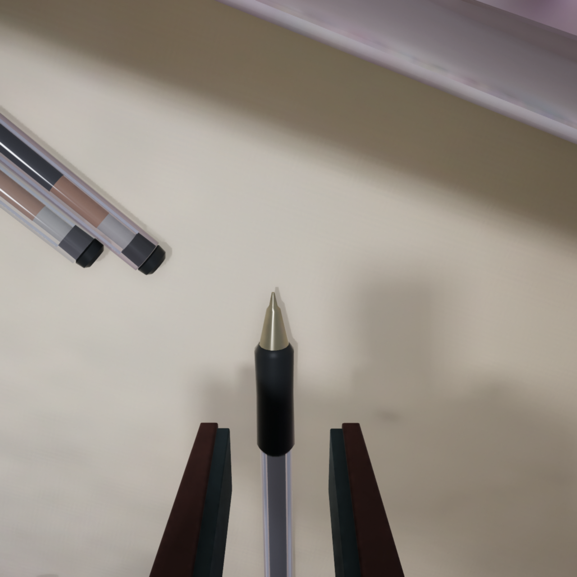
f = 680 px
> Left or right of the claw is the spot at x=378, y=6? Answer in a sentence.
Relative to my fingers, the spot at x=378, y=6 is on my right.
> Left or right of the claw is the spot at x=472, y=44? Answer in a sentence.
Relative to my fingers, the spot at x=472, y=44 is on my right.
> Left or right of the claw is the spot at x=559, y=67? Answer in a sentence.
Relative to my fingers, the spot at x=559, y=67 is on my right.
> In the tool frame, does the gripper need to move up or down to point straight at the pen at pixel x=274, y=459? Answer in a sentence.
In the end effector's frame, the vertical direction toward the pen at pixel x=274, y=459 is down.
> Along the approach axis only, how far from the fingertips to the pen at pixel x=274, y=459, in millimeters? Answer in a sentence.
Along the gripper's pointing direction, the pen at pixel x=274, y=459 lies ahead of the fingertips by 30 mm.
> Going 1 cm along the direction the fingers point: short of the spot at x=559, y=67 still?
yes
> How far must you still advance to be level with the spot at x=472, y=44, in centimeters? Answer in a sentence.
Counting only the direction the gripper points, the spot at x=472, y=44 is ahead of the jaw tips by 0.6 cm.
